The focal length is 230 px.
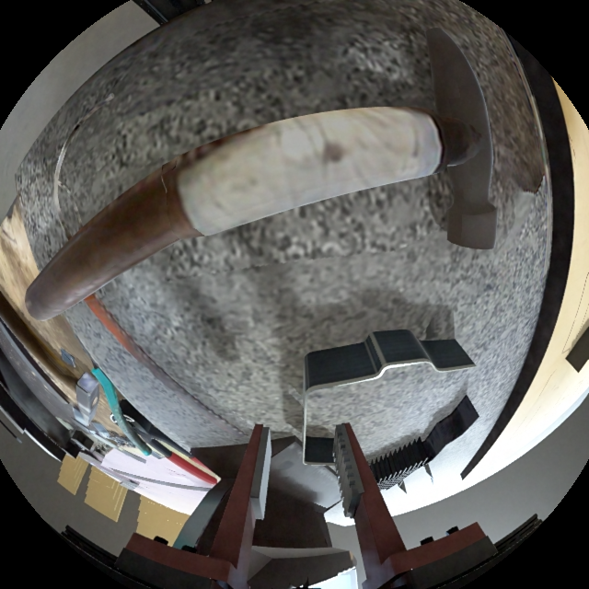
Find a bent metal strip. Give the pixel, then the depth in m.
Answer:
(379, 356), 0.091 m

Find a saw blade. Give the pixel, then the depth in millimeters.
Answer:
(136, 348), 111 millimeters

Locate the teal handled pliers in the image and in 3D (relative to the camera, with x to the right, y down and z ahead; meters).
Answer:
(111, 392), at (-0.165, 0.089, 0.151)

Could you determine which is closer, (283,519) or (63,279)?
(63,279)

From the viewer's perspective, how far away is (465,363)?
0.299 feet

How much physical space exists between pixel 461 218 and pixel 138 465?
57.2cm

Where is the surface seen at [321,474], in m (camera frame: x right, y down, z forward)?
(0.026, 0.170, 0.173)

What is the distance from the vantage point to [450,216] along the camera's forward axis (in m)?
0.071

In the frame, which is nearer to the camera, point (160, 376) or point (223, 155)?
point (223, 155)

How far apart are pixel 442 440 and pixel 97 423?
0.453 metres

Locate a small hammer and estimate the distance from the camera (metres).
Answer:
(218, 184), 0.051 metres

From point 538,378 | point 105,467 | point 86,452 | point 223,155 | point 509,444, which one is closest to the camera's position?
point 223,155

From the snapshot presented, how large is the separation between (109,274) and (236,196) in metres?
0.060

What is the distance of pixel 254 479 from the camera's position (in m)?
0.062

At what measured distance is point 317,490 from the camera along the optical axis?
0.599 ft

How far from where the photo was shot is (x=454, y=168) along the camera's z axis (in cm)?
6.0

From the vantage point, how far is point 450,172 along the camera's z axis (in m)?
0.064

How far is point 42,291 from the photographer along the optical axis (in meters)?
0.064

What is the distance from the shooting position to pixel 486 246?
2.49 inches

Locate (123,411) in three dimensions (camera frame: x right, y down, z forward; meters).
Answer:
(-0.174, 0.120, 0.171)

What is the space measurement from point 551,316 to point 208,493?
27.1cm
